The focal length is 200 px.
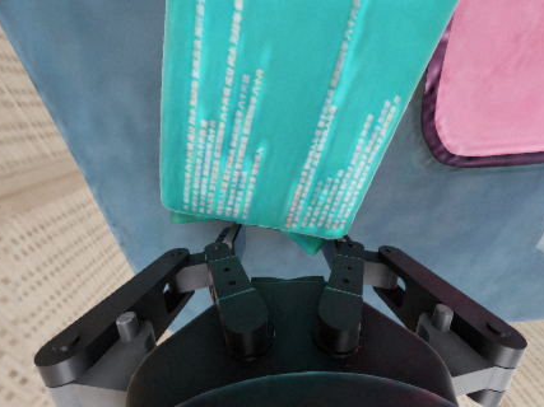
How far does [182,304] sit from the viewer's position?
10.2 cm

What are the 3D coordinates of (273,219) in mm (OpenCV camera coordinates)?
(2, 7, 97)

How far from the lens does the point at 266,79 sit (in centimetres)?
7.2

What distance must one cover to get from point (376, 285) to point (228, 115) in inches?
4.24

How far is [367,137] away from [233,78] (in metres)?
0.055

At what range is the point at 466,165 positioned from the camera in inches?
4.95

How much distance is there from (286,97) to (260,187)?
1.45 inches

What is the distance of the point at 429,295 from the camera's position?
0.073 m

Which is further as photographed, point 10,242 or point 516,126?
point 10,242

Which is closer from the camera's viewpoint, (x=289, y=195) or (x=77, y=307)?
(x=289, y=195)

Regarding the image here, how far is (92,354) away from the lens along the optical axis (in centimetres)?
6.1

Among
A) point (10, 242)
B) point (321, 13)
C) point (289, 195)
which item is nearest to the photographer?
point (321, 13)

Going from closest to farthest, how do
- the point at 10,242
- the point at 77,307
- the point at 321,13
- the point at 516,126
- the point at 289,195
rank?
the point at 321,13 → the point at 289,195 → the point at 516,126 → the point at 10,242 → the point at 77,307

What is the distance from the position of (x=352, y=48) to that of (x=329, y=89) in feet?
0.045

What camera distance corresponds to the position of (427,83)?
10.6 cm

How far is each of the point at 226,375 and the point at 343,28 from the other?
10.5cm

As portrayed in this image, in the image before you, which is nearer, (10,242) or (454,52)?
(454,52)

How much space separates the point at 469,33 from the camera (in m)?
0.096

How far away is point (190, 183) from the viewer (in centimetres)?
9.1

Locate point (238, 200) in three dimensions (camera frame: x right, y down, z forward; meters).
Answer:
(-0.014, -0.002, 0.093)

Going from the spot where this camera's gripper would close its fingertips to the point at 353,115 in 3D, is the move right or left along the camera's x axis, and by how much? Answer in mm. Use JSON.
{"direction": "right", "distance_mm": 22}

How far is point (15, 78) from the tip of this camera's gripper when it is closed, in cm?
61.5

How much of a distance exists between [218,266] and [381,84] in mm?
93

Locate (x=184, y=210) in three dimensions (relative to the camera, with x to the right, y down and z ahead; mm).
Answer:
(-39, 3, 97)

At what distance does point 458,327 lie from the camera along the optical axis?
0.205 ft

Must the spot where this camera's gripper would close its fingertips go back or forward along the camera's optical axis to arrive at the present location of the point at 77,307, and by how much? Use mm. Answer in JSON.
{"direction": "forward", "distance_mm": 286}

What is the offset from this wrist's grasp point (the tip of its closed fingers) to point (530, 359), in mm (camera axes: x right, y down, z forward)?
(732, 422, 371)
